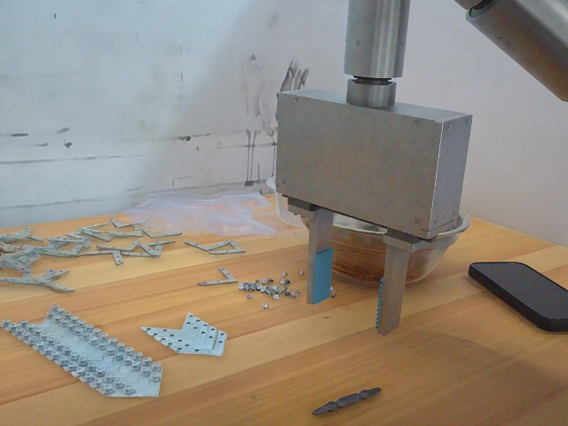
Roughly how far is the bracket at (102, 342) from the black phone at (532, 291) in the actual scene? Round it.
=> 0.43 m
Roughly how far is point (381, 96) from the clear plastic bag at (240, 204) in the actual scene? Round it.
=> 0.47 m
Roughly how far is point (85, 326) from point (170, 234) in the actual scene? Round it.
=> 0.26 m
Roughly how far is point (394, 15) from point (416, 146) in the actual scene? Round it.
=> 0.09 m
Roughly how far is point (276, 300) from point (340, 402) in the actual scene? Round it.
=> 0.18 m
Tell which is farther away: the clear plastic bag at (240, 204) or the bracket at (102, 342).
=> The clear plastic bag
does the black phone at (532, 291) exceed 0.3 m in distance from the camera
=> Yes
